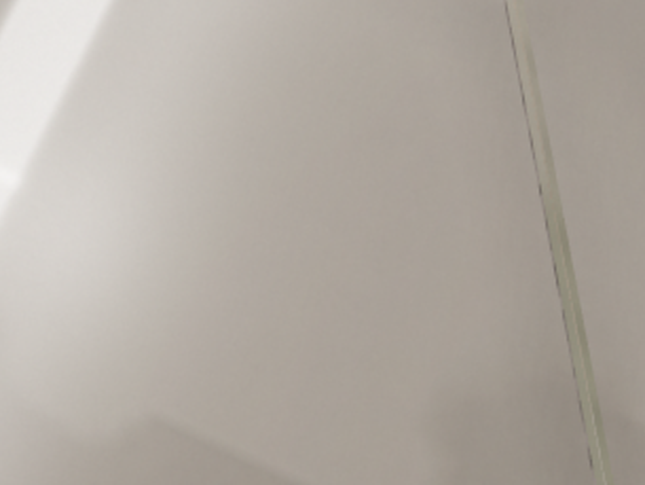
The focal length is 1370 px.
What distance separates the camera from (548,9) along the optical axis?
0.134 meters

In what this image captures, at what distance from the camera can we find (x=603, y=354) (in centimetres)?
12.8

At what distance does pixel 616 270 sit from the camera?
130 mm

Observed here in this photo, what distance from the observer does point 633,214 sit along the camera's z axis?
5.14 inches
